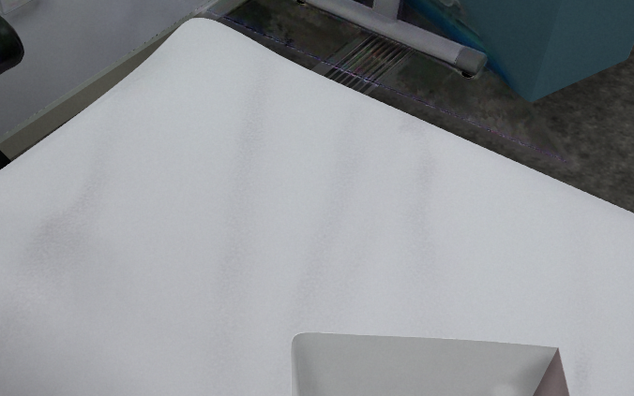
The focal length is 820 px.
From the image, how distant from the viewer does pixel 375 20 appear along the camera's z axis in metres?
1.884

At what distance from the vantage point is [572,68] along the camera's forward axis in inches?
70.67

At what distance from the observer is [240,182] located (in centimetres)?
56.4

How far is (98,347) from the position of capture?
468 mm

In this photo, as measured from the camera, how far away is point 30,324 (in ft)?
1.562

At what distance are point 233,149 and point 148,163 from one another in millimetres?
60

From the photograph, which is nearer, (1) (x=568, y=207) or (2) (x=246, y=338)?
(2) (x=246, y=338)

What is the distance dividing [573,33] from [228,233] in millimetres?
1359

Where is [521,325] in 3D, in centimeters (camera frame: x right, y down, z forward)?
(12.4, 7.7, 49.5)

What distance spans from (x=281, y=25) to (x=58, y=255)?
1.488 meters

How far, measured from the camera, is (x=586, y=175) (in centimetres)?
163.8

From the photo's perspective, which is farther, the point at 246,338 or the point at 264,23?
the point at 264,23

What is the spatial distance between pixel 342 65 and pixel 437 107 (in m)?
0.240

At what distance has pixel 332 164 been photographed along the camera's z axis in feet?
1.909

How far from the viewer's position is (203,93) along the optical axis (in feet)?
2.058

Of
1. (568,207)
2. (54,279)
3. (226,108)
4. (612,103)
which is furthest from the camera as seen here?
(612,103)

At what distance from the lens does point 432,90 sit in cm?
179.6

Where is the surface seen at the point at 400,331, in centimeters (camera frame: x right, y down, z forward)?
(4.9, 8.0, 48.7)

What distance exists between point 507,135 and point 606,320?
1.244m

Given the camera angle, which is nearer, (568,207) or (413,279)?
(413,279)

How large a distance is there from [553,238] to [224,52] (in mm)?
299

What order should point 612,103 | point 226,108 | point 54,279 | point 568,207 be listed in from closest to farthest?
1. point 54,279
2. point 568,207
3. point 226,108
4. point 612,103

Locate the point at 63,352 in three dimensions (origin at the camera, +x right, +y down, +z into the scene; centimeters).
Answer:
(-14.4, 8.8, 46.5)
